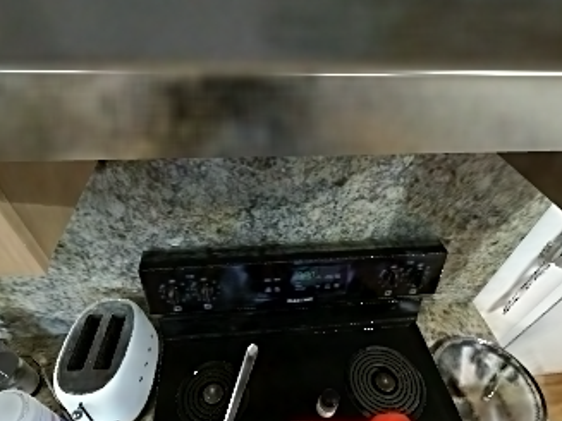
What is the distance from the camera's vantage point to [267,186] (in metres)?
0.70

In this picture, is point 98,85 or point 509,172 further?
point 509,172

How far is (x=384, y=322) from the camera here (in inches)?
35.92

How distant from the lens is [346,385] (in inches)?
30.21

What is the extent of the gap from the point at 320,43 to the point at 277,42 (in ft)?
0.06

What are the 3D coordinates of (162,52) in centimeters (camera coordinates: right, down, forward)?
(-4.7, -5.9, 14.2)

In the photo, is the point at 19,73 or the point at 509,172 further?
the point at 509,172

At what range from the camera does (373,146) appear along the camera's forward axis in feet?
0.56

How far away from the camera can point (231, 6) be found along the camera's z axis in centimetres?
16.8

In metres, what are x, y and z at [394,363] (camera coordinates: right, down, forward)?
(0.312, 0.430, 0.817)

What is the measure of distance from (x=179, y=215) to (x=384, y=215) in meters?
0.48

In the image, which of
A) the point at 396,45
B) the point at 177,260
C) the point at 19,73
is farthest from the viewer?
the point at 177,260

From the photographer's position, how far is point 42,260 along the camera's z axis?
0.38 metres

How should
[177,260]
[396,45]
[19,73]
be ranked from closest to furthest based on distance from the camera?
[19,73] → [396,45] → [177,260]

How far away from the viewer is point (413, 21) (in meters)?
0.17

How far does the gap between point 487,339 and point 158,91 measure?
119.0 cm

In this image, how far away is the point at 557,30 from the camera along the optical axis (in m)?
0.18

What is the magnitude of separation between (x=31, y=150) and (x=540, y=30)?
25.1cm

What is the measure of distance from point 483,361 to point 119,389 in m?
0.99

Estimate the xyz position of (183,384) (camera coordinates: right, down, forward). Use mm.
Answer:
(-250, 453, 753)

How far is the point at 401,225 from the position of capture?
0.82 meters

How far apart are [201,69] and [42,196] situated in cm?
37.5
